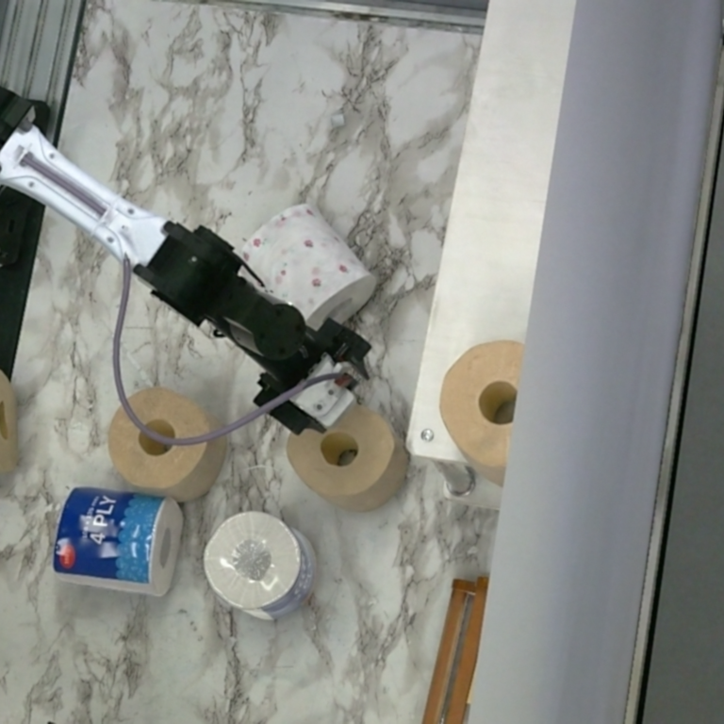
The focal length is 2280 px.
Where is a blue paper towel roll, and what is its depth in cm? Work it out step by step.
Pixel: (144, 550)
Endpoints: (56, 531), (177, 549)
Span in pixels = sqrt((177 - 56)^2 + (549 - 531)^2) = 122 px
Physical span: about 14.2 cm
Depth = focal length * physical span / span in pixels = 2280 * 14.2 / 122 = 265.4 cm
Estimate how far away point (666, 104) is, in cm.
195.9
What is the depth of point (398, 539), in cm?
251.0
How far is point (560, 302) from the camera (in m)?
1.404
